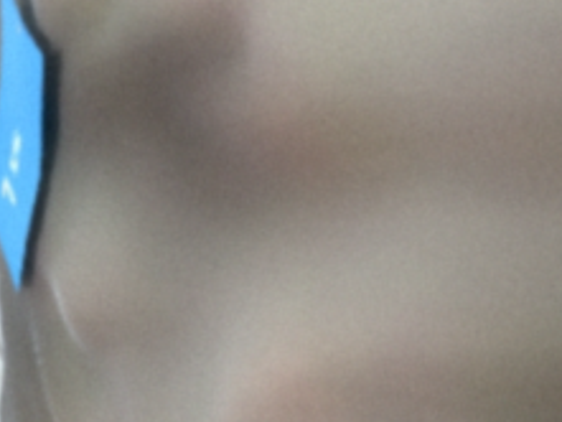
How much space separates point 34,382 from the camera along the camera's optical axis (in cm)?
45.7

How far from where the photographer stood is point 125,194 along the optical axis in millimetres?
365

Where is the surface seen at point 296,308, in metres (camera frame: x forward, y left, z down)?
(0.284, -0.003, 0.021)

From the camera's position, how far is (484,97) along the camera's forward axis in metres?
0.221

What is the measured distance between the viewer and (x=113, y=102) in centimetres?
35.6

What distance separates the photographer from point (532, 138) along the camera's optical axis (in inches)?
8.47

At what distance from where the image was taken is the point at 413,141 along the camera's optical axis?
0.803ft

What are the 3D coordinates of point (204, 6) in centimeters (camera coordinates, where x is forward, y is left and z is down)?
(29.6, 1.7, -4.6)

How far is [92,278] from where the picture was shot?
37.9 cm

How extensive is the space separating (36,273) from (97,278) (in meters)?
0.069

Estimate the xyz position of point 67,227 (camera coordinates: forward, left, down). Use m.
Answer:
(0.407, 0.066, 0.005)

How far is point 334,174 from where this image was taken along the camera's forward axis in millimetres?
270

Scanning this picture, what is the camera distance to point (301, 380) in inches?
11.04
